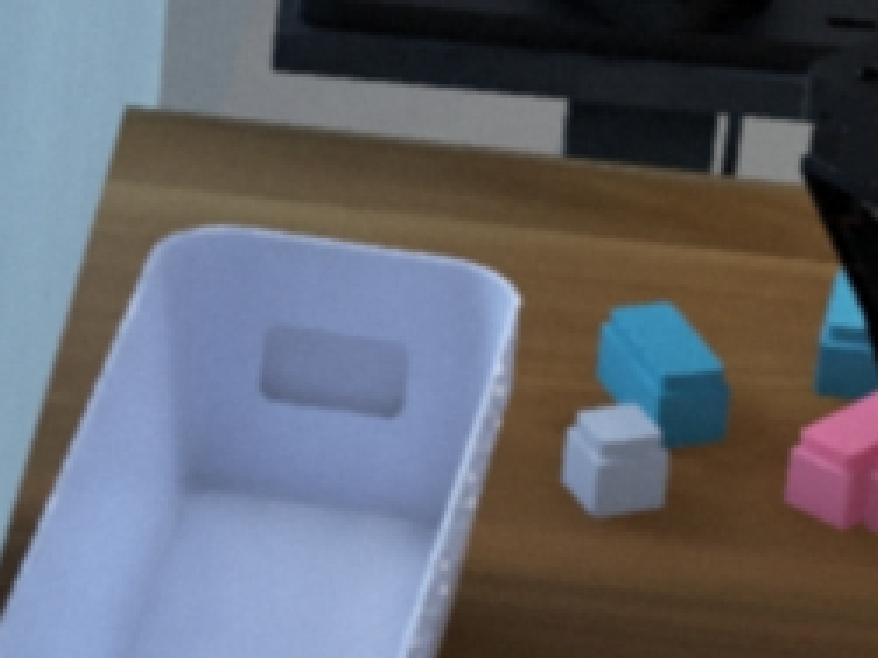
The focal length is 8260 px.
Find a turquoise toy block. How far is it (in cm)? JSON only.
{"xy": [680, 376], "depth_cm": 211.2}
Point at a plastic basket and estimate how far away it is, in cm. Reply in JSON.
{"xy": [313, 526], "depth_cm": 201.9}
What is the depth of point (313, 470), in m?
2.024
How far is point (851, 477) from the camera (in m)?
2.084
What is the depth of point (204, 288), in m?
2.009
